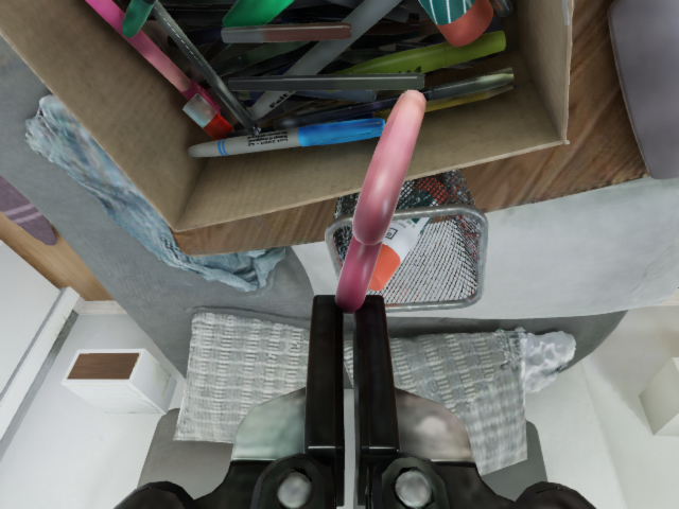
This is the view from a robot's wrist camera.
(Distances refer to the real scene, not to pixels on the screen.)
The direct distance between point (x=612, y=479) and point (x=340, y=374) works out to 182.9 cm.
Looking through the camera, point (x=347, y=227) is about 33.1 cm away.
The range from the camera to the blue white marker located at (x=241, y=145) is 28.8 cm.
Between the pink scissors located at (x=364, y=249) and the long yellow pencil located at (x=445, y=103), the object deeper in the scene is the long yellow pencil.
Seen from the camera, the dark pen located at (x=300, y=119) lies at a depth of 26.8 cm.
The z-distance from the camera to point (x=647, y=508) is 147.7 cm.
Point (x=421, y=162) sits 24.6 cm from the camera.
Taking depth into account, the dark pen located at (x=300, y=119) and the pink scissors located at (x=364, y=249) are 19.7 cm apart.
